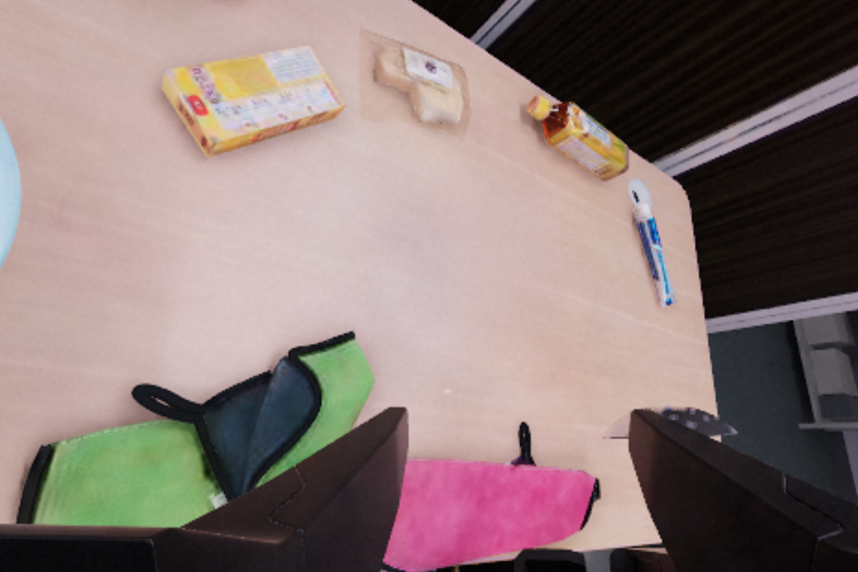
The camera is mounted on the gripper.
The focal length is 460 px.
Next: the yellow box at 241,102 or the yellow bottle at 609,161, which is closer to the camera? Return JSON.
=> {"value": "yellow box"}
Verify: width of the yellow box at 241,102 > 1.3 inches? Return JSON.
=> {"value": true}
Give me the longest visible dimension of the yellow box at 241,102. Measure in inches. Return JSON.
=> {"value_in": 6.0}
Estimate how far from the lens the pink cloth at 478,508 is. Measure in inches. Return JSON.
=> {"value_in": 18.9}
